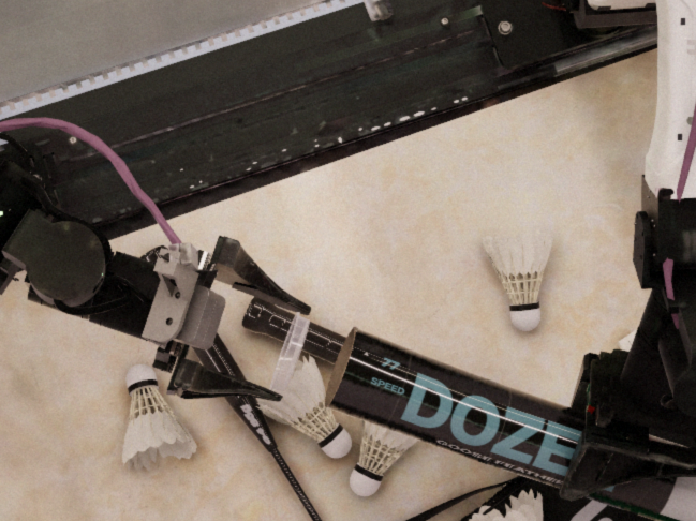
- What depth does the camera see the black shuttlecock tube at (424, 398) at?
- Approximately 156 centimeters
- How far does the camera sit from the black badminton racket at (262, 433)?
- Approximately 172 centimeters
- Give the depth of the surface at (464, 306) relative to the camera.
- Approximately 178 centimeters
